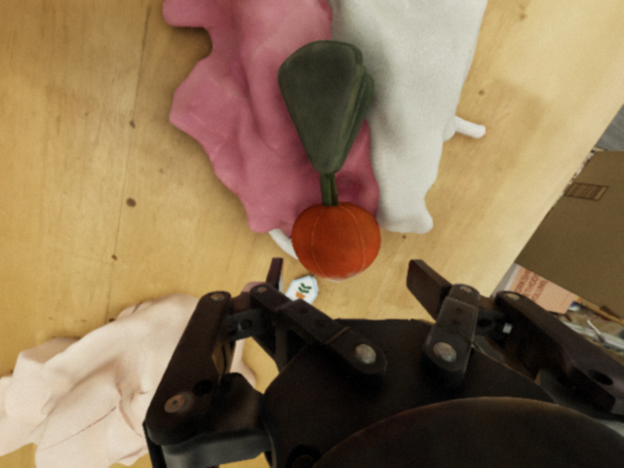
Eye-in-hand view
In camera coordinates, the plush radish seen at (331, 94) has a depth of 15.5 centimeters.
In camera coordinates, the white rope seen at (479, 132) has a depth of 23.3 centimeters.
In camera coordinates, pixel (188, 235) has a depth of 26.2 centimeters.
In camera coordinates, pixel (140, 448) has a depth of 23.8 centimeters.
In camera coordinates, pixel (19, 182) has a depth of 23.5 centimeters.
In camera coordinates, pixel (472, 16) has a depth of 15.9 centimeters.
